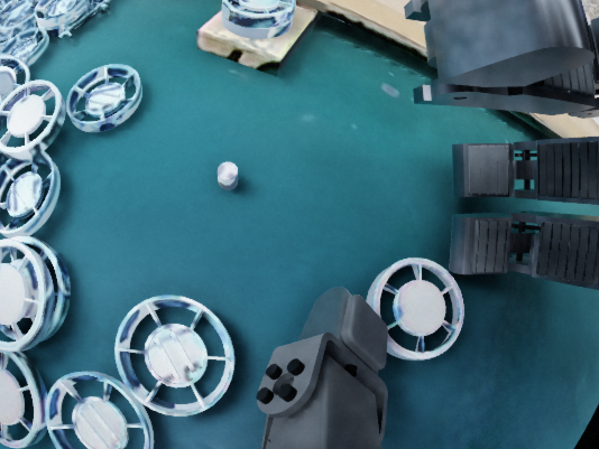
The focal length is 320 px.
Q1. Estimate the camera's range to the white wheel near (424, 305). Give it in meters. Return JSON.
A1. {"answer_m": 0.110}

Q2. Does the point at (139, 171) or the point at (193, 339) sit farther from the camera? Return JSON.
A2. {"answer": "point at (139, 171)"}

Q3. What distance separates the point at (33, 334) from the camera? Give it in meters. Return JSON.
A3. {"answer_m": 0.077}

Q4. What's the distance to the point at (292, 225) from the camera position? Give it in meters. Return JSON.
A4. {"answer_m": 0.122}

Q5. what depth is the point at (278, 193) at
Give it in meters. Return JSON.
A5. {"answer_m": 0.127}

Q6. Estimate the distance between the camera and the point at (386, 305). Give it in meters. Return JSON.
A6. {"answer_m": 0.116}

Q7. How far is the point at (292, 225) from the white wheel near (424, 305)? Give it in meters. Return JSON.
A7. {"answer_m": 0.058}

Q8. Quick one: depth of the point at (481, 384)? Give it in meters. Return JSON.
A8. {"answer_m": 0.107}

